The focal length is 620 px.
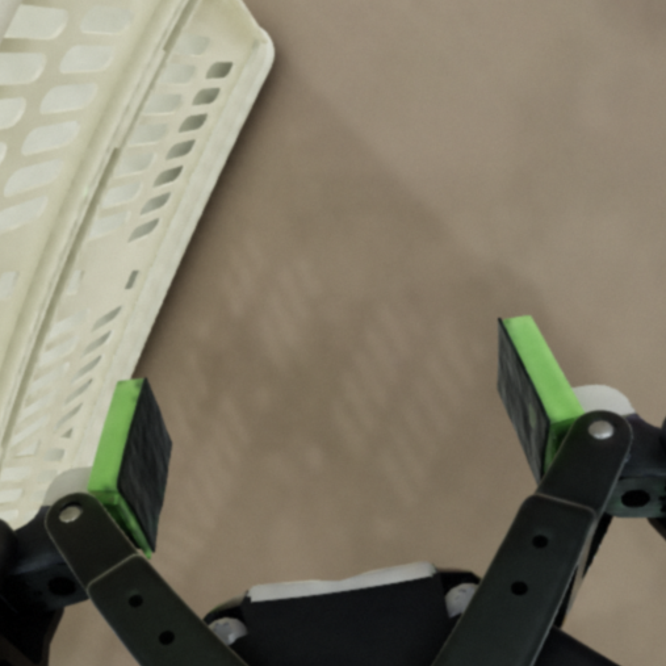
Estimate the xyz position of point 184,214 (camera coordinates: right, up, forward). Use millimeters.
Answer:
(-60, 47, 239)

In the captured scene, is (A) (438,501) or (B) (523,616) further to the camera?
(A) (438,501)

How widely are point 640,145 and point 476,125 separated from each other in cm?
7.4

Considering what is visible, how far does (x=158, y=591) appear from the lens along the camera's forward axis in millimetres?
89

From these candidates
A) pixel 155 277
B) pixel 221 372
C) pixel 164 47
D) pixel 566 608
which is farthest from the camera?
pixel 221 372

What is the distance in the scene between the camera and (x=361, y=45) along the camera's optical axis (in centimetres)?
24.0

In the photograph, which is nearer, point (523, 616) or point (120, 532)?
point (523, 616)

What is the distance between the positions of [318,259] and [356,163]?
0.04m

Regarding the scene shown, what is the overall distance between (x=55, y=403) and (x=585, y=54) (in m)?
0.26

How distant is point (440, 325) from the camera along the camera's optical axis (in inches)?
9.94

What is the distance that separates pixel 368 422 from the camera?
10.29 inches

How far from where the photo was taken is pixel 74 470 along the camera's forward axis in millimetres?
128

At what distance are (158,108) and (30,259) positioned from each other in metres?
0.12

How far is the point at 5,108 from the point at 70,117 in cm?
15.5

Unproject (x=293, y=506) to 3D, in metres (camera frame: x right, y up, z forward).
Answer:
(-0.017, -0.078, 0.271)

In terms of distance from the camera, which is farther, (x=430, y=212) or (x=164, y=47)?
(x=430, y=212)

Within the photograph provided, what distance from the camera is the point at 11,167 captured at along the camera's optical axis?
0.423ft

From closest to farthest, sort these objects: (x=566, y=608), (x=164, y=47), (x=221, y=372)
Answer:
(x=566, y=608) → (x=164, y=47) → (x=221, y=372)

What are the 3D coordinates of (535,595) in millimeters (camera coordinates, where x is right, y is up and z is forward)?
(28, -38, 80)

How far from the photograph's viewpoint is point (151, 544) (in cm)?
12.8

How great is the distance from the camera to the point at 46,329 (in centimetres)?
17.8

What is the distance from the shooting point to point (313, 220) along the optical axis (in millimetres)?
253

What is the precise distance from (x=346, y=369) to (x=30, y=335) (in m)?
0.13
